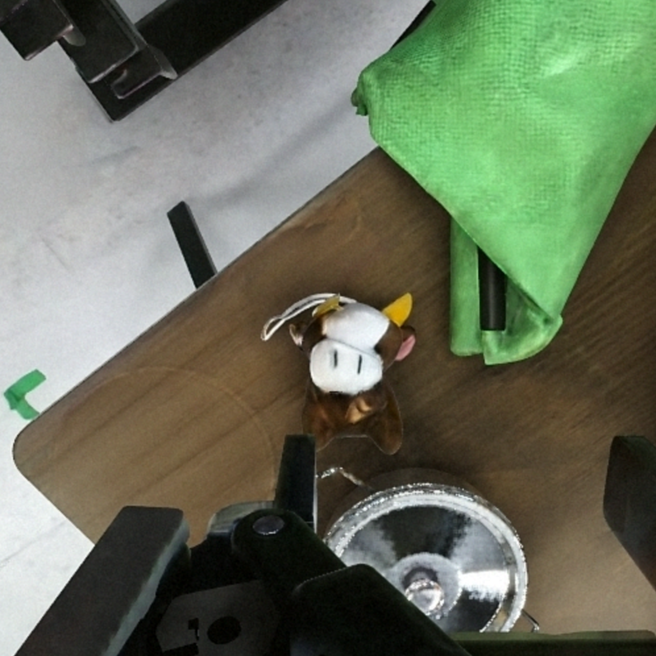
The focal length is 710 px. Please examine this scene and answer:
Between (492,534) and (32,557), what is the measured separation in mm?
1038

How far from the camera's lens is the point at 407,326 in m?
0.32

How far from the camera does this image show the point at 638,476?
0.484 feet

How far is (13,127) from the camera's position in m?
0.99

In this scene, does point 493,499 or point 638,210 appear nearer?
point 638,210

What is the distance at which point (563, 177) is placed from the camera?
0.902 feet

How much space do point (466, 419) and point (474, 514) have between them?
0.04 m

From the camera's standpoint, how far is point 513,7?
273mm

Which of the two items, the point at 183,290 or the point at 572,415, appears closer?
the point at 572,415

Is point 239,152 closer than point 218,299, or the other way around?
point 218,299

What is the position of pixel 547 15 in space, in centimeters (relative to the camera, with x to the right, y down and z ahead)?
(8.4, -12.0, 27.2)

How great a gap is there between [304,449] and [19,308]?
1003 mm

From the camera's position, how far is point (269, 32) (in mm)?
953

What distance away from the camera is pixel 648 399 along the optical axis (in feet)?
1.09

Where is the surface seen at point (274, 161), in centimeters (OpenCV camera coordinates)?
(-7.3, -23.0, 99.6)

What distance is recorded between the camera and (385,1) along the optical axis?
0.94m

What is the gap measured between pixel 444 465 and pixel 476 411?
3.1cm

